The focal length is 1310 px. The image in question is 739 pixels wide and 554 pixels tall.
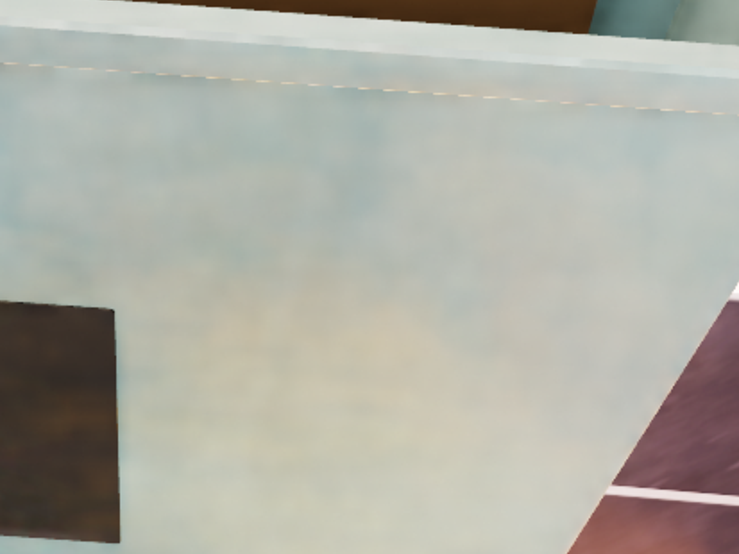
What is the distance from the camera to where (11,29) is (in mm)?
98

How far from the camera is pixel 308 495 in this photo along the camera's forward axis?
0.522 ft

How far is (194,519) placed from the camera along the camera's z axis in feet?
0.54

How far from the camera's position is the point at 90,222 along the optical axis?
12.0 cm

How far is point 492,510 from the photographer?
6.34 inches

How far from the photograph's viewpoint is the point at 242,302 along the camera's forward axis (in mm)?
129

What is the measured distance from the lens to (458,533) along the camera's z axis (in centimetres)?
16.6

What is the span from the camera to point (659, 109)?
10.8 cm

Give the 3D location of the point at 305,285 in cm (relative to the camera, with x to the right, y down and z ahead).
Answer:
(-0.6, 0.1, 12.7)

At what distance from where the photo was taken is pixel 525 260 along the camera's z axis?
124 mm
